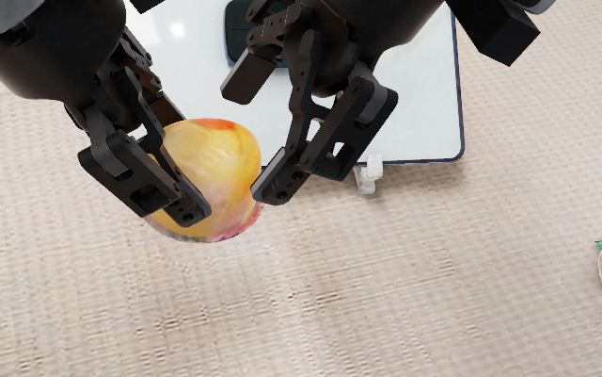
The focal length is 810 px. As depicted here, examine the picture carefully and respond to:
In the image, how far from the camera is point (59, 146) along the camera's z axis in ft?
2.379

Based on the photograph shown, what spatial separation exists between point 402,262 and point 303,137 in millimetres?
256

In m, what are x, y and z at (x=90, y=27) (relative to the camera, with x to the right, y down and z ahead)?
(-0.100, -0.076, 0.387)

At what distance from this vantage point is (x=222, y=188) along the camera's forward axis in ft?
1.575

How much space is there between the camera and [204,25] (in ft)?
2.232

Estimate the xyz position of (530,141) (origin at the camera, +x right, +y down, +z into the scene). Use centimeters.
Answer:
(22.1, -4.5, 78.3)

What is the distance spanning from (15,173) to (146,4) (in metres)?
0.381

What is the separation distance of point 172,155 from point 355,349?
0.217 m

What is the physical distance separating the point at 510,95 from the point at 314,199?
10.20 inches

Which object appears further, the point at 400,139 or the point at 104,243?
the point at 400,139

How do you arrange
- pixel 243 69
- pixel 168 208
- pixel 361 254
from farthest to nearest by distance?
pixel 361 254 → pixel 243 69 → pixel 168 208

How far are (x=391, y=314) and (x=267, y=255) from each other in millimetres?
110

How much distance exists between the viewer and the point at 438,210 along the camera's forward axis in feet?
2.325

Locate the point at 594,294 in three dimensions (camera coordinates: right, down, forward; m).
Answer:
(0.237, 0.086, 0.658)

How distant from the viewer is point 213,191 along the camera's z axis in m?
0.479

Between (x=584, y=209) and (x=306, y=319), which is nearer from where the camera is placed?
(x=306, y=319)

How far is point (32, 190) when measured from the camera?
68.6 centimetres

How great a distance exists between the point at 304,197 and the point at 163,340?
7.26 inches

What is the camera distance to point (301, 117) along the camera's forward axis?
0.440 metres

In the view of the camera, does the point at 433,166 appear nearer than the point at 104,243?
No

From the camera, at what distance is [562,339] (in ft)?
2.048

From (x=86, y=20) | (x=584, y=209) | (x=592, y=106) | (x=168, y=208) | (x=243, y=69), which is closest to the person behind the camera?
(x=86, y=20)

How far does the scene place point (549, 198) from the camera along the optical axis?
731 millimetres
